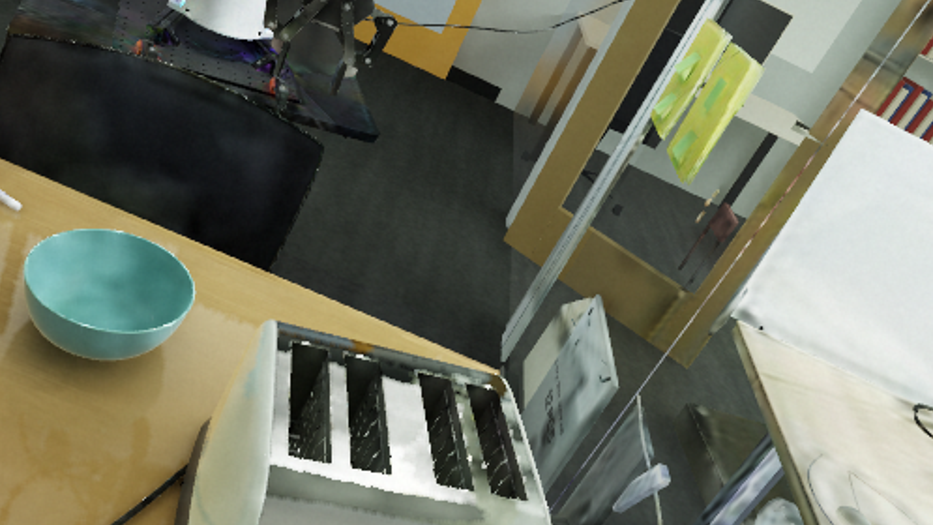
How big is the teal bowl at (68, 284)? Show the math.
Real span ~ 16.9 cm
Opposite edges: (24, 294), (194, 294)
Span in the image = 194 - 24 = 170 px
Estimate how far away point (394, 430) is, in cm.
65.4
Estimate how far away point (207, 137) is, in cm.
117.1
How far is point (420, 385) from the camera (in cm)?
74.7
